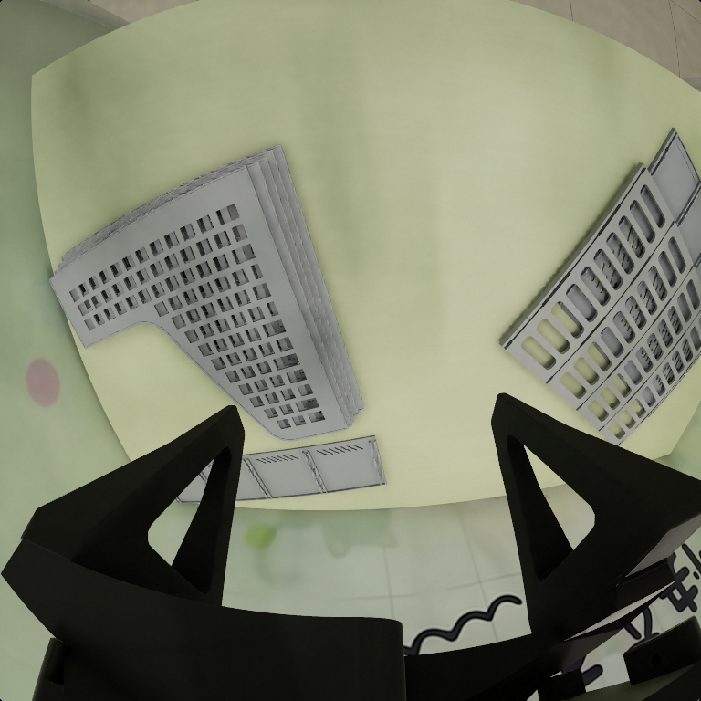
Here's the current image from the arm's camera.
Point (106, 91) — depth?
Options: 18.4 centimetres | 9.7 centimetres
18.4 centimetres
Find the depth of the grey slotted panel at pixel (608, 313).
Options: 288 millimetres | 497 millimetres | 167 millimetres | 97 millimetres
288 millimetres
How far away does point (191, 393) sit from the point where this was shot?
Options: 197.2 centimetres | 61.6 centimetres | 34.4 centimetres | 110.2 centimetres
34.4 centimetres
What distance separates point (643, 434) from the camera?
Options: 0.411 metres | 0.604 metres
0.411 metres
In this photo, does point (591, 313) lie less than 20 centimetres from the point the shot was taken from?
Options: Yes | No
No
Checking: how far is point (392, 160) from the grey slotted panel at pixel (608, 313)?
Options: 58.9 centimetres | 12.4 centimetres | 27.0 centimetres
27.0 centimetres
